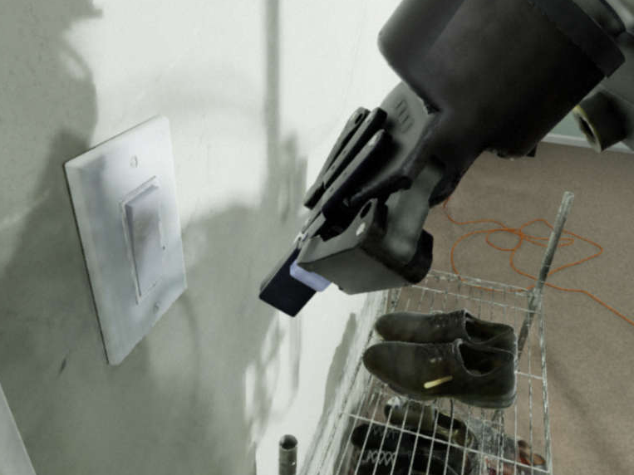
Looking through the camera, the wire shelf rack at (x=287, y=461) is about 60.1 centimeters away.
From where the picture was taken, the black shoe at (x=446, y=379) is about 103.4 centimeters away.
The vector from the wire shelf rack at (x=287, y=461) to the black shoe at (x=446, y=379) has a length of 52.6 centimeters.
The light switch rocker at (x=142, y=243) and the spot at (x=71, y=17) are 11.9 centimeters apart.
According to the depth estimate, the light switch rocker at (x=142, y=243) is 29.0 centimeters from the camera.
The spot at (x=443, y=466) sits 129.2 centimeters from the camera.
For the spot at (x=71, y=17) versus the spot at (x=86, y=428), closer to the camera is the spot at (x=71, y=17).
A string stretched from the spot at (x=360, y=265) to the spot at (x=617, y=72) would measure 13.0 centimeters.
